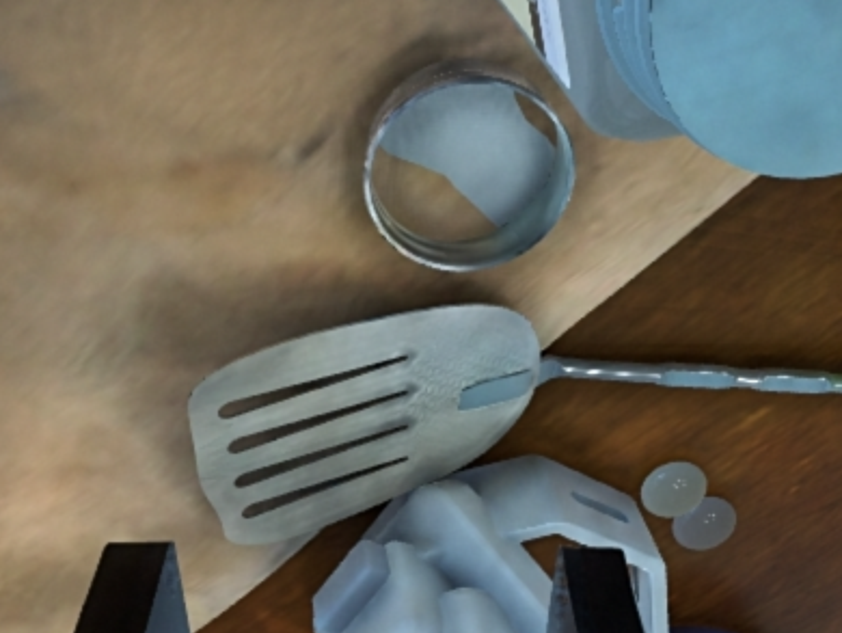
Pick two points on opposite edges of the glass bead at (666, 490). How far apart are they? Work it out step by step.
Real span ≈ 1.8 cm
Opposite edges: (641, 490), (705, 490)
Apparent span = 705 − 641 = 64 px
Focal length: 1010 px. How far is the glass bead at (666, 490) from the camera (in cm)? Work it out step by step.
Depth = focal length × real span ÷ apparent span = 1010 × 1.8 ÷ 64 = 28.4 cm
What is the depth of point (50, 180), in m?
0.206
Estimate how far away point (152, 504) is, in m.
0.264
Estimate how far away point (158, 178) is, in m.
0.209
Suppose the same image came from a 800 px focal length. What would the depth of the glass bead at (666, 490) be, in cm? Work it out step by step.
Depth = focal length × real span ÷ apparent span = 800 × 1.8 ÷ 64 = 22.5 cm
